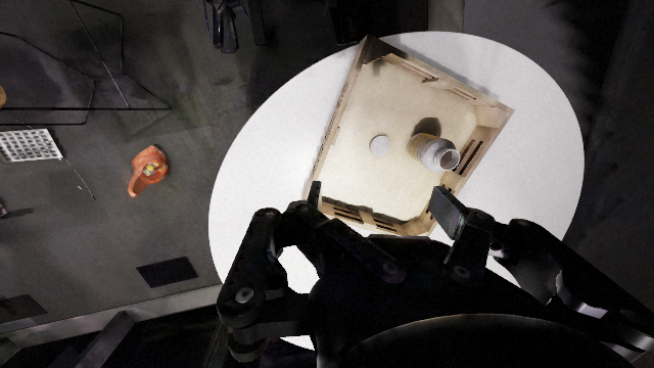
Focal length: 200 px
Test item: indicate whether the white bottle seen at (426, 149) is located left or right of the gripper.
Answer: right
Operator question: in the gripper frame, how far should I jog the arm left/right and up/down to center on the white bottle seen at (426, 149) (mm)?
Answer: right 119 millimeters and down 16 millimeters
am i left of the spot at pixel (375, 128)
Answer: yep
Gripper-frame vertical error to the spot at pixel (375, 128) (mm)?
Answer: up 7 millimeters
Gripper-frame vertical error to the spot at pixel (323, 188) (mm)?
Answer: down 114 millimeters
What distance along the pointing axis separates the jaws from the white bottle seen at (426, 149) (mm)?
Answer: 174 millimeters
